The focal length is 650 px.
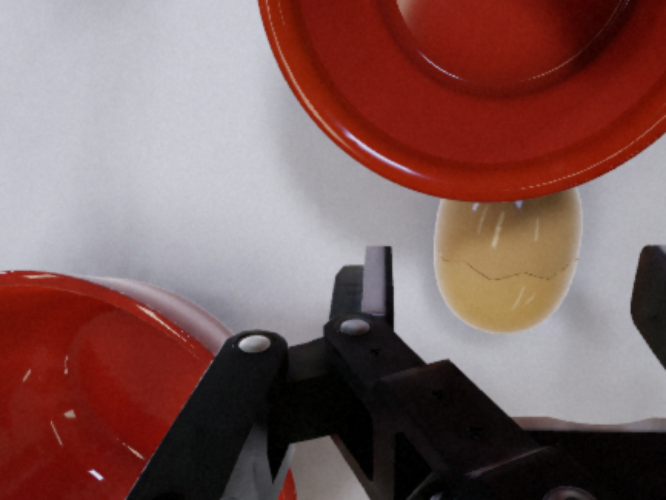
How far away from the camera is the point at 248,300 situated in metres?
0.263

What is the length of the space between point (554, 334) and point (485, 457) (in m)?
0.164

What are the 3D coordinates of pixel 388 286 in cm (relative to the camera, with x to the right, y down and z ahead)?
(1.2, 0.8, 13.8)

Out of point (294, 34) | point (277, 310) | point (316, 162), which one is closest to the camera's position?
point (294, 34)

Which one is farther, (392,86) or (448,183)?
(392,86)

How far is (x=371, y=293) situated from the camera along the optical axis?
136mm

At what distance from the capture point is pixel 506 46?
0.195m

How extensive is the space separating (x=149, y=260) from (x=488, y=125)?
15.6cm

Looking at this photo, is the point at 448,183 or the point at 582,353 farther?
the point at 582,353

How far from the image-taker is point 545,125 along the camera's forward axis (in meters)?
0.158

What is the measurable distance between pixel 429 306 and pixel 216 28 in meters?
0.123

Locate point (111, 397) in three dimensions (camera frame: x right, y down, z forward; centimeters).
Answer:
(-10.1, 6.8, 29.9)

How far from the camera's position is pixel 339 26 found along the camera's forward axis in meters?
0.160

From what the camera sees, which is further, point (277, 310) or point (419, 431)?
point (277, 310)

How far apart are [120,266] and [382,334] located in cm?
18.4

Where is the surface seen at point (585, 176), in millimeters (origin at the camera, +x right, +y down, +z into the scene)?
(50, -15, 129)

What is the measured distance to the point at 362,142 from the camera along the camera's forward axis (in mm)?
139

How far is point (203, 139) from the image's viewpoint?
0.239 meters

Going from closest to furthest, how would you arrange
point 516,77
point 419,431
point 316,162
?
point 419,431 → point 516,77 → point 316,162

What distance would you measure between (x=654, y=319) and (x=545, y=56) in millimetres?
86

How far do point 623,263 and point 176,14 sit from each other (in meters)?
0.172

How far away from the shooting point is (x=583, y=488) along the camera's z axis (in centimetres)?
7.3

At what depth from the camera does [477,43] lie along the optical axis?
19.7 cm
